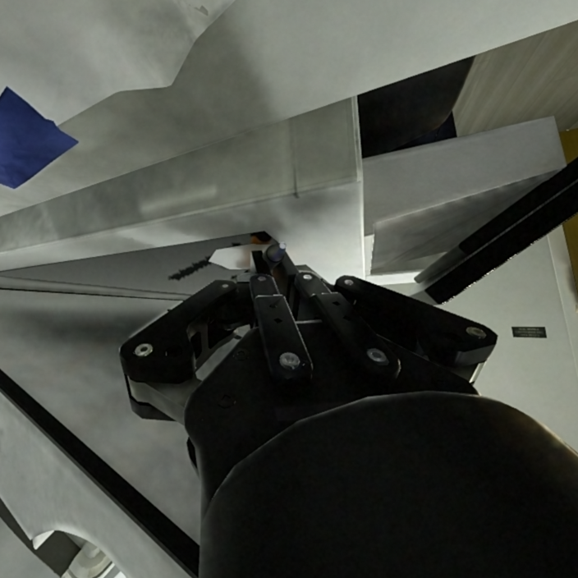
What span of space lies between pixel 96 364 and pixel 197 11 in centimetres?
25.8

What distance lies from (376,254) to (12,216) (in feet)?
1.197

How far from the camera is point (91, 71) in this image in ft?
0.167

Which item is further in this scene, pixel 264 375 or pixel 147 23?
pixel 264 375

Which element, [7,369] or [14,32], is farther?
[7,369]

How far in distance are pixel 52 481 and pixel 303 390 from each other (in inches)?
5.93

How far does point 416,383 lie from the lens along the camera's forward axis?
87mm

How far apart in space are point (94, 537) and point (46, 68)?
18.0 cm

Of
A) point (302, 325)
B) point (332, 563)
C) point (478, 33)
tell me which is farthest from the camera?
point (302, 325)

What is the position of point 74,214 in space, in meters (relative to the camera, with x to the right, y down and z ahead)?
(-0.131, -0.046, 0.129)

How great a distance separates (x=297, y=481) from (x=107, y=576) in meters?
0.497

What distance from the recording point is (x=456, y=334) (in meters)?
0.107

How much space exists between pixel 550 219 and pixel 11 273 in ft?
1.445

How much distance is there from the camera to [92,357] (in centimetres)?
21.7

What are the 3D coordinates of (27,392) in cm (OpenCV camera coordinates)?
(-17.2, 6.6, 14.4)

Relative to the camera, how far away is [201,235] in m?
0.139

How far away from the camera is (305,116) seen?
100mm

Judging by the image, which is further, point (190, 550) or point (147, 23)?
point (190, 550)

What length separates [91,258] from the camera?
0.565ft

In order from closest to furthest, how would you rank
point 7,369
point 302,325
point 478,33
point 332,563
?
point 332,563 → point 478,33 → point 302,325 → point 7,369

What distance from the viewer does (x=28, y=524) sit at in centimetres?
12.5

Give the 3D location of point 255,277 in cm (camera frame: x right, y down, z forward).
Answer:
(-2.0, -0.7, 12.5)

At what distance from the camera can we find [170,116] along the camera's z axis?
7.1 cm
